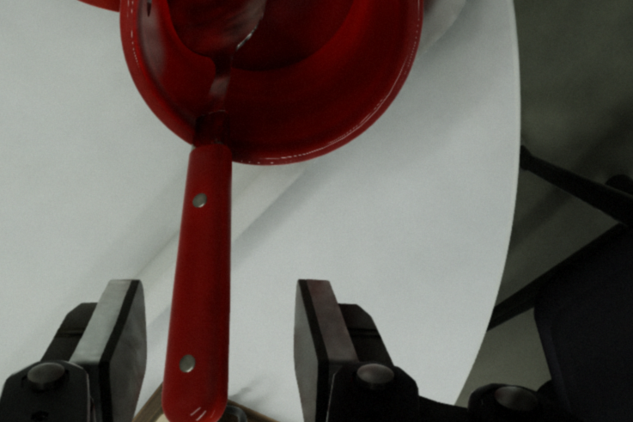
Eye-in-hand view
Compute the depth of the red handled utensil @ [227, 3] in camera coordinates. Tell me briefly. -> Somewhere near 9.9 inches.
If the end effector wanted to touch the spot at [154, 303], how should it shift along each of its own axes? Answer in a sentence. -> It's 1.4 inches to the left, 2.9 inches down and 6.5 inches forward in the gripper's frame.
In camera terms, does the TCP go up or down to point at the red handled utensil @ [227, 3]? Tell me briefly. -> Move up in the image.
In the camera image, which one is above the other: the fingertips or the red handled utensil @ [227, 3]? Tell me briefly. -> In the camera image, the red handled utensil @ [227, 3] is above the fingertips.
